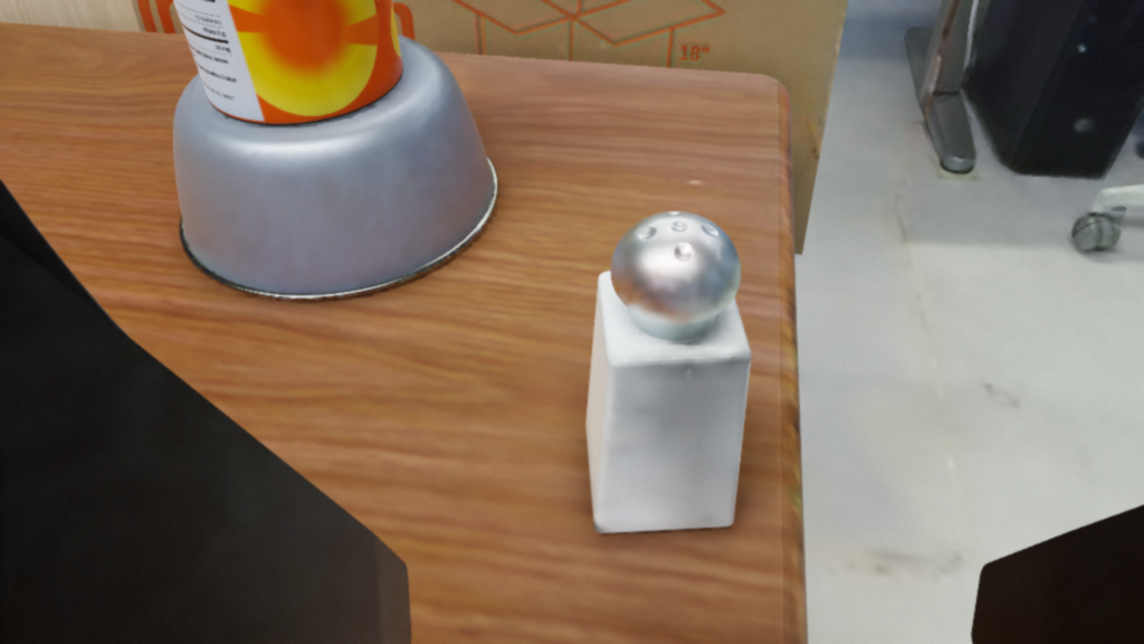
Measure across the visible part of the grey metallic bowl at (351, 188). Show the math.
Actual size: about 10.2 cm
Opposite edges: (179, 202), (482, 145)
Size in the image = sqrt((482 - 179)^2 + (202 - 145)^2) = 308 px
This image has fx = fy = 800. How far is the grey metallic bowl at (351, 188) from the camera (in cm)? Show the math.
Distance = focal length * actual size / size in the image = 800 * 10.2 / 308 = 26.5 cm
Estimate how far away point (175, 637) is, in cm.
4.6
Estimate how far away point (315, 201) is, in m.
0.246
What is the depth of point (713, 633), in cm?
17.9
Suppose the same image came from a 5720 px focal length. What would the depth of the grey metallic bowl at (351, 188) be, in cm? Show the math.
Distance = focal length * actual size / size in the image = 5720 * 10.2 / 308 = 189.4 cm
